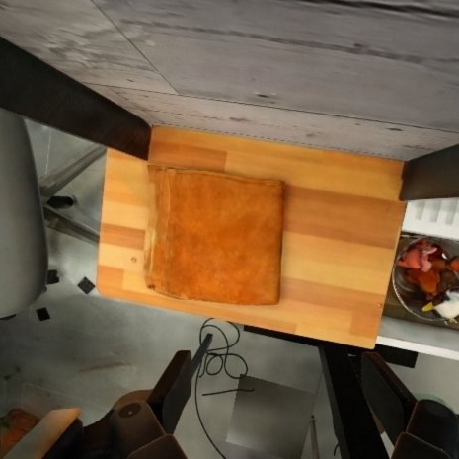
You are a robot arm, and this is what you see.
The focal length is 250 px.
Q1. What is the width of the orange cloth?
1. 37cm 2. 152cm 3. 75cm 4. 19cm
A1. 4. 19cm

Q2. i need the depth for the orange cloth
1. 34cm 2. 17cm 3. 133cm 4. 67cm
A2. 1. 34cm

